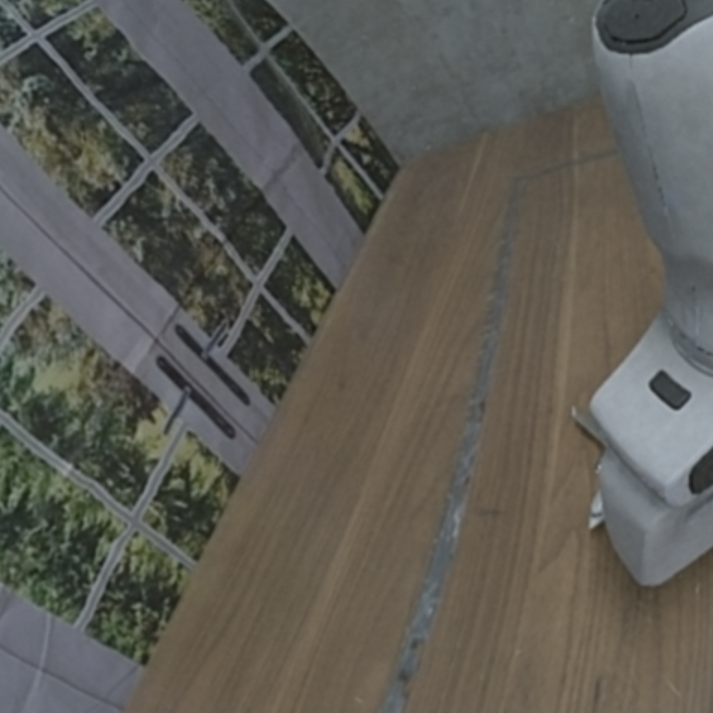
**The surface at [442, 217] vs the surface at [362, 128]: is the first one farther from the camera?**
no

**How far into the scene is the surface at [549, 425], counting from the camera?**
approx. 18.6 in

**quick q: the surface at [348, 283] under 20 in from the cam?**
no

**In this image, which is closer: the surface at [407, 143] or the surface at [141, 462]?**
the surface at [141, 462]

